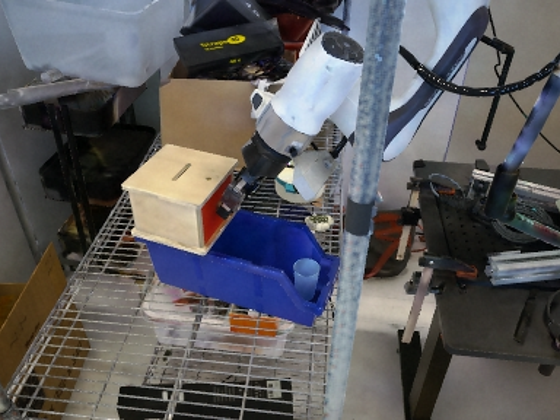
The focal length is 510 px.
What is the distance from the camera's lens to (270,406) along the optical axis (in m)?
1.345

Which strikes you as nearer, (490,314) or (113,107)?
(490,314)

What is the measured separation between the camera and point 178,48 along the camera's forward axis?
133.9 centimetres

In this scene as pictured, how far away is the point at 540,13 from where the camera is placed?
167.9 centimetres

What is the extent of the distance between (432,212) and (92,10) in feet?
3.412

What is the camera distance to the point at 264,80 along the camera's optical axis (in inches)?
49.44

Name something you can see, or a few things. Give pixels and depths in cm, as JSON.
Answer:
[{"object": "blue plastic bin", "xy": [229, 267], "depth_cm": 89.0}, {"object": "wooden box", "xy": [158, 187], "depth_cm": 84.4}, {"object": "light blue cup", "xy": [302, 273], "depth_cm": 97.7}, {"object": "black box", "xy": [245, 47], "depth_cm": 133.9}]

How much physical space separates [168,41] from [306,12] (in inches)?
18.21

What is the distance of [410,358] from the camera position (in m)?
1.648

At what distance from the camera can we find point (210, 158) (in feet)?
3.018

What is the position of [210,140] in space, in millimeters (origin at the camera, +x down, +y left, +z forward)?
(-180, 180, 1321)

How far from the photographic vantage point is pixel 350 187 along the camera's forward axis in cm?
46.4

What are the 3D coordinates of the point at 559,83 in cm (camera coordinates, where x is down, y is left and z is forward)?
(-13.3, -29.3, 54.0)

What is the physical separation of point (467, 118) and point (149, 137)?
121.3 cm

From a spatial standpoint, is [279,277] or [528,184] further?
[528,184]

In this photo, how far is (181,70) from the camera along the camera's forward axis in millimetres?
1415

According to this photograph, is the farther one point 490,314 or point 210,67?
point 210,67

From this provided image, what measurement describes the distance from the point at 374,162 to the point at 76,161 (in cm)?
139.1
